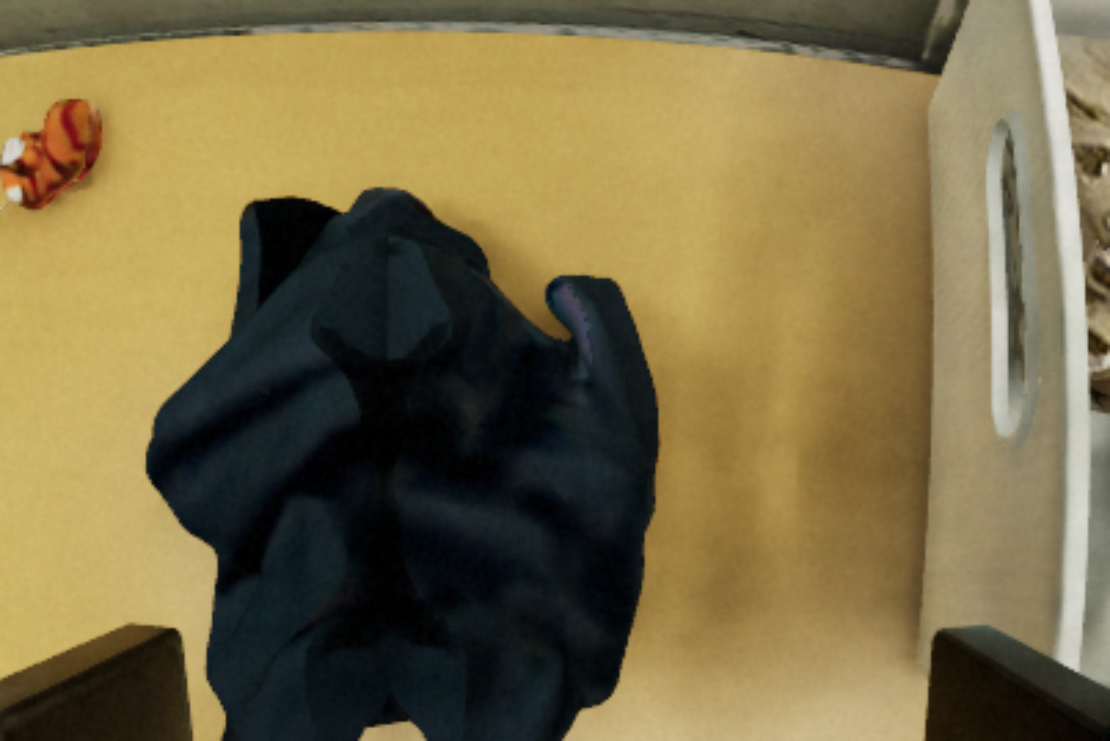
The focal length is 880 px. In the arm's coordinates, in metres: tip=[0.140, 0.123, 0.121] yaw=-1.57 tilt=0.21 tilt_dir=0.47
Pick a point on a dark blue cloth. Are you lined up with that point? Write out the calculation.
Dark blue cloth: pixel (359, 370)
Going straight down, the gripper lands at: (620, 631)
Offset right in the image ≈ -0.080 m
Offset up in the image ≈ 0.080 m
Image right, in the arm's axes = (cos(yaw), sin(yaw)) = (cos(-1.57), sin(-1.57)) = (0.001, -1.000)
Image up, in the arm's axes = (-sin(yaw), cos(yaw)) = (1.000, 0.001)
Move = offset right × image right + offset up × image up = -0.080 × (0.001, -1.000) + 0.080 × (1.000, 0.001) = (0.080, 0.080) m
Goal = tip + move = (0.140, 0.123) + (0.080, 0.080) = (0.220, 0.203) m
Distance to move = √(0.080² + 0.080²) = 0.113 m
Lined up (within 0.02 m)? 0.113 ≥ 0.02, so no
